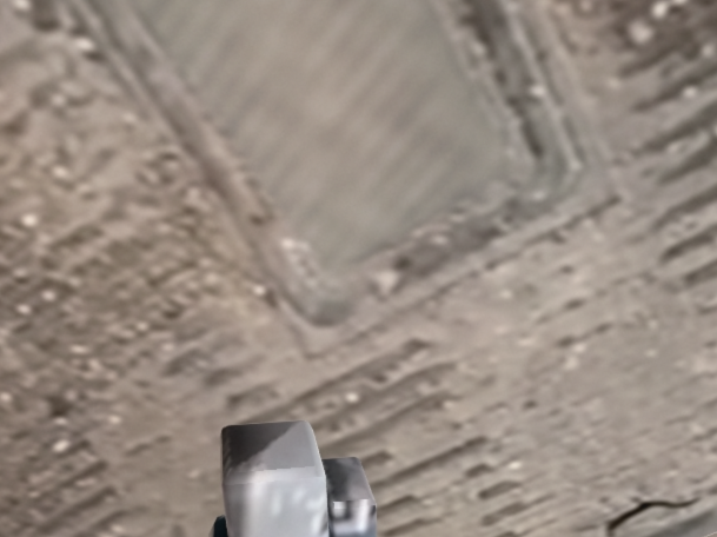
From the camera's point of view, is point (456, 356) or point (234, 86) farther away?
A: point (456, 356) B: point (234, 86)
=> A
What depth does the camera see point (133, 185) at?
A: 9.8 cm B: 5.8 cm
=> A
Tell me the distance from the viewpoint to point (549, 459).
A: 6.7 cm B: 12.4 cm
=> B
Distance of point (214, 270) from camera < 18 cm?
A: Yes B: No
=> A
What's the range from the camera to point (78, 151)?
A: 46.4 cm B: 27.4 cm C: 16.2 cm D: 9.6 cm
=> D
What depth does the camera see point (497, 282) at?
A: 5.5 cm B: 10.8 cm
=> B
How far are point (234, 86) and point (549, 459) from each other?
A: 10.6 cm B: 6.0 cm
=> A
